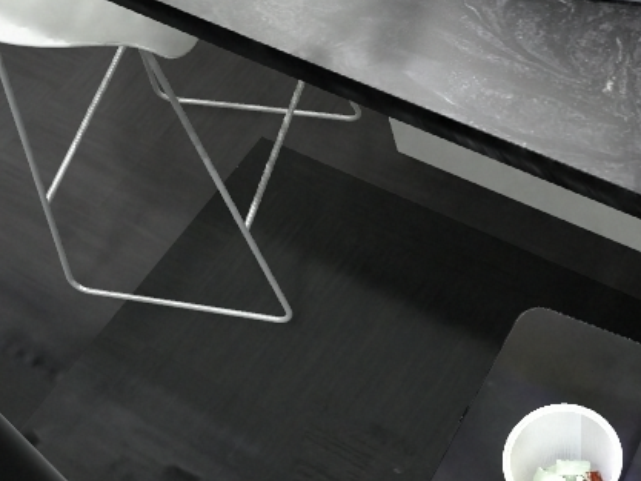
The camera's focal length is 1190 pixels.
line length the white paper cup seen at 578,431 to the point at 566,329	6.2 inches
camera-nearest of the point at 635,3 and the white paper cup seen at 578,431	The white paper cup seen at 578,431
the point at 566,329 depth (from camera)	41.8 inches
